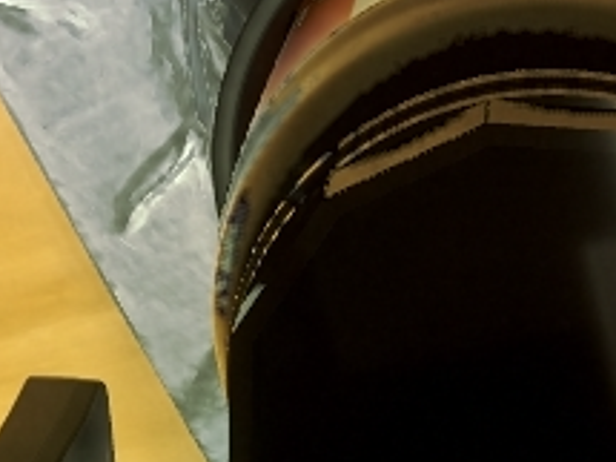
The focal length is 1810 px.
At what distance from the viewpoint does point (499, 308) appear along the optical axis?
0.537 feet

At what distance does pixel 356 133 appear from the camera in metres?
0.16

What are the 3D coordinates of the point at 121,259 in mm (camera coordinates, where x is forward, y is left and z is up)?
(307, 31, -5)

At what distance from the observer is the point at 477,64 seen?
0.541 ft

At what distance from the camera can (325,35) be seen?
7.37 inches

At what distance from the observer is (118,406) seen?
317 mm

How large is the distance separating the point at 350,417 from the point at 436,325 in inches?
0.49

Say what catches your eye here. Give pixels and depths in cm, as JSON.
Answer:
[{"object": "jar", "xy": [499, 331], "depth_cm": 16.4}]

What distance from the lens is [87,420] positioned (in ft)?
0.52

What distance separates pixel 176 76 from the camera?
29.4 centimetres

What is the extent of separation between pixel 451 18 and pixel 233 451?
0.148ft

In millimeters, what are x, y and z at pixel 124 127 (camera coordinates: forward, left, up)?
(298, 30, 17)

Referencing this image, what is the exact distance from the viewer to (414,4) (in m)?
0.18
